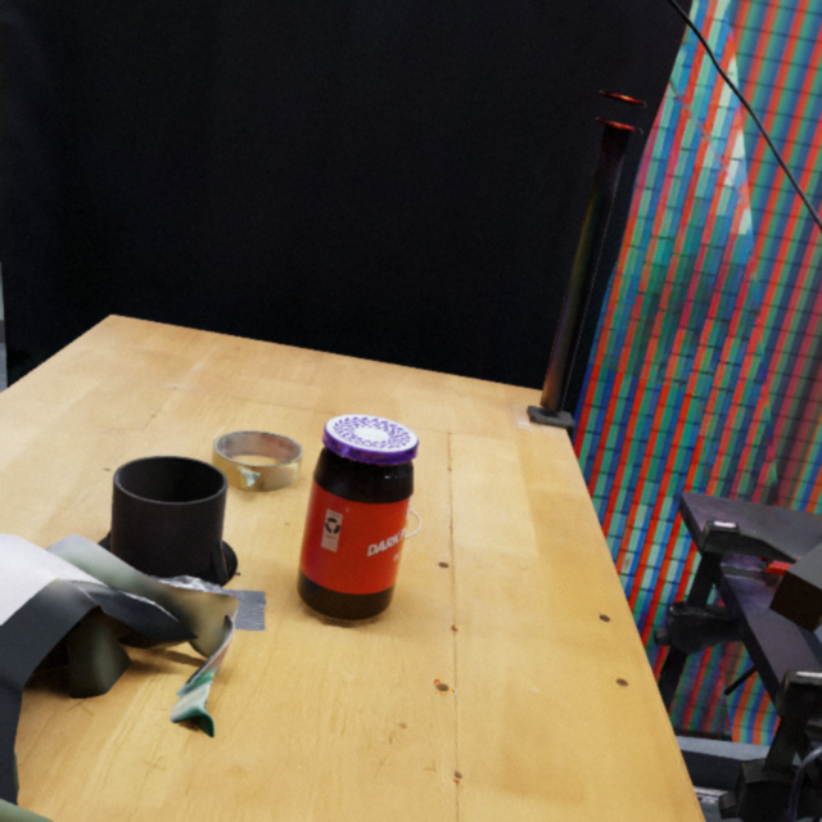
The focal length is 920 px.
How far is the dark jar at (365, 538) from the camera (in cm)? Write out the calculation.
Real size ≈ 6.9 cm
Endpoints: (304, 528), (403, 545)
Size in the image = √((403 − 304)² + (545 − 528)²) = 100 px
Distance = focal length × real size ÷ size in the image = 920 × 6.9 ÷ 100 = 63.5 cm
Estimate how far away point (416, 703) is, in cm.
57.3
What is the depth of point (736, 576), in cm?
85.1
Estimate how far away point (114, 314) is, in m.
1.23
